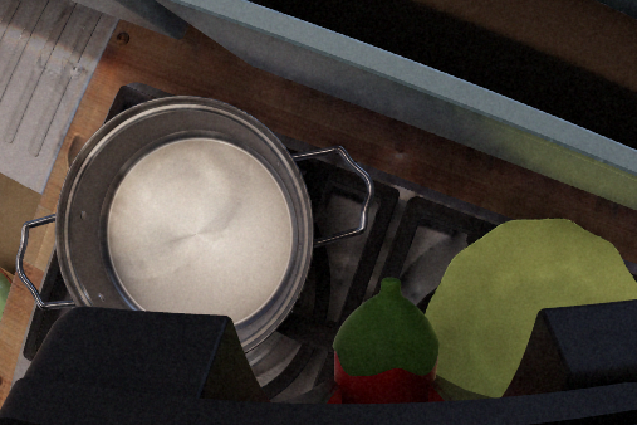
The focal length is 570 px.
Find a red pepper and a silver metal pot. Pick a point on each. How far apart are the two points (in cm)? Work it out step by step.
Red pepper: at (395, 340), depth ≈ 12.6 cm
Silver metal pot: at (235, 203), depth ≈ 22.0 cm
Gap across the image ≈ 6.7 cm
Depth gap = 22.0 - 12.6 = 9.4 cm
Total distance = sqrt(gap across the image^2 + depth gap^2) = sqrt(6.7^2 + 9.4^2) = 11.5 cm
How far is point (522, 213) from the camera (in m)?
0.264
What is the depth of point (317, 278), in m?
0.223
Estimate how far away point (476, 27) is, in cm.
13.2
